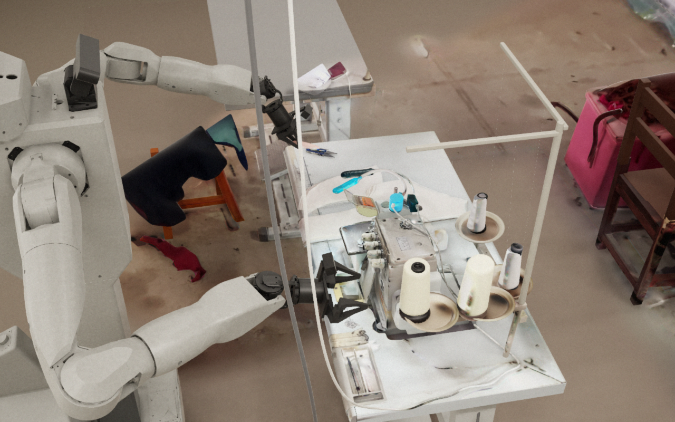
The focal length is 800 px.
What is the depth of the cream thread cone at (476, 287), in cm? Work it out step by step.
Physical span ≈ 6.5 cm
Edge pixels: (460, 285), (490, 289)
Span in the image = √((490 − 460)² + (289 − 285)²) = 30 px
Distance = focal length × physical span / span in the image = 800 × 6.5 / 30 = 173.3 cm
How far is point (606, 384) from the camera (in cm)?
289.3
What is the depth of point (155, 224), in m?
3.229
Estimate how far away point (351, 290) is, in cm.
223.9
